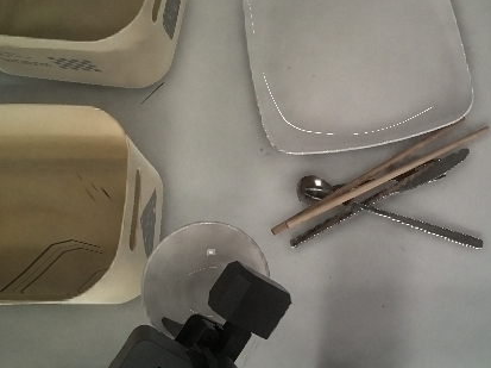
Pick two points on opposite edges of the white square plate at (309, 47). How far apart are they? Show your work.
Actual size ≈ 23.8 cm
Edges: (251, 73), (458, 29)
Size in the image = √((458 − 251)² + (73 − 29)²) = 212 px
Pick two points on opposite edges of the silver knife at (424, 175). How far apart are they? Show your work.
Actual size ≈ 12.1 cm
Edges: (367, 205), (469, 152)
Size in the image = √((469 − 367)² + (205 − 152)²) = 115 px
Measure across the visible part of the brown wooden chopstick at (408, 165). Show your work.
Actual size ≈ 24.1 cm
Edges: (286, 225), (488, 127)
Size in the image = √((488 − 286)² + (225 − 127)²) = 225 px
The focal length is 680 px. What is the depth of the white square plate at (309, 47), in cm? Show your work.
Depth = focal length × actual size ÷ size in the image = 680 × 23.8 ÷ 212 = 76.3 cm
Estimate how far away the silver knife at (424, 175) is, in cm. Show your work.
Depth = focal length × actual size ÷ size in the image = 680 × 12.1 ÷ 115 = 71.5 cm
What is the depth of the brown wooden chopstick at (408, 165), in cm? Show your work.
Depth = focal length × actual size ÷ size in the image = 680 × 24.1 ÷ 225 = 72.8 cm
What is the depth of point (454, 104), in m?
0.732
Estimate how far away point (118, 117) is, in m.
0.780
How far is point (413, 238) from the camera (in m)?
0.706
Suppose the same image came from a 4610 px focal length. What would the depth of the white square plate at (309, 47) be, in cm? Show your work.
Depth = focal length × actual size ÷ size in the image = 4610 × 23.8 ÷ 212 = 517.5 cm
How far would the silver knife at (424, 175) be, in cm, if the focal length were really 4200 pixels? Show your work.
Depth = focal length × actual size ÷ size in the image = 4200 × 12.1 ÷ 115 = 441.9 cm
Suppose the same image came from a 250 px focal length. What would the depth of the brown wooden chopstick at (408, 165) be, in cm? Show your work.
Depth = focal length × actual size ÷ size in the image = 250 × 24.1 ÷ 225 = 26.8 cm
